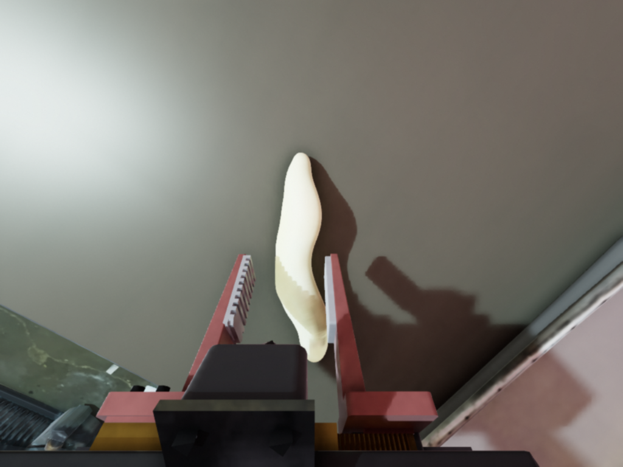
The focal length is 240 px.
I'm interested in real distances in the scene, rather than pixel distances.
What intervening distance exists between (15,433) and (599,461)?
1758mm

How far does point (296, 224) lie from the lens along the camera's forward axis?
0.459 ft

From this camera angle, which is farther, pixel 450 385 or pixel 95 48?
pixel 450 385

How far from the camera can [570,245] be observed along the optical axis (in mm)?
195

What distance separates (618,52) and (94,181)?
37.0 centimetres

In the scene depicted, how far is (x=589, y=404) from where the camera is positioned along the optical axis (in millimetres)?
222

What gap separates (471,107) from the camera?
0.553ft

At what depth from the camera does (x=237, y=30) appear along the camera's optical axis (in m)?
0.149

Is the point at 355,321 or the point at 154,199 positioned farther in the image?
the point at 355,321

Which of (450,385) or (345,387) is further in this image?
(450,385)

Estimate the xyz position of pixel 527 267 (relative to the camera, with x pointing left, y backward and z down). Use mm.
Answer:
(-175, -195, 27)

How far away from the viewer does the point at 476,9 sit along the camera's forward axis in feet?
0.516

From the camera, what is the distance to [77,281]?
0.168m

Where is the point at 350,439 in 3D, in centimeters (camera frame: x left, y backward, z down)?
(-1.3, -7.7, 6.6)

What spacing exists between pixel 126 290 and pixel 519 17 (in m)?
0.327

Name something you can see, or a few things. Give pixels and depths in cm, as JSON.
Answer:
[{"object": "curved cream strip", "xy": [299, 291], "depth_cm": 14.7}]

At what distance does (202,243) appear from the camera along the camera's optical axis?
17.0 cm

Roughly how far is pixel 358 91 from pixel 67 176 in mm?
197
